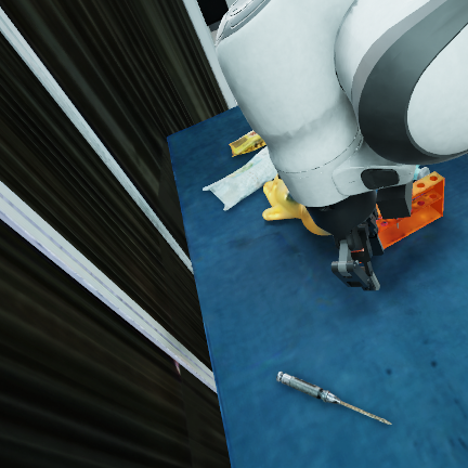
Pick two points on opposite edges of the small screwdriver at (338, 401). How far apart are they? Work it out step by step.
Real span ≈ 16.6 cm
Edges: (277, 374), (390, 424)
Apparent span = √((390 - 277)² + (424 - 374)²) = 124 px
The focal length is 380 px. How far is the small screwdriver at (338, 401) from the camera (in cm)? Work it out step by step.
Depth = focal length · real span / apparent span = 380 · 16.6 / 124 = 50.9 cm
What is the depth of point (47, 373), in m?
0.432
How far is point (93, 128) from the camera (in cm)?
97.5
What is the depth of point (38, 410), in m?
0.395
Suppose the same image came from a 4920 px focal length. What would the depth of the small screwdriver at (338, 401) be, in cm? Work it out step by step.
Depth = focal length · real span / apparent span = 4920 · 16.6 / 124 = 658.6 cm
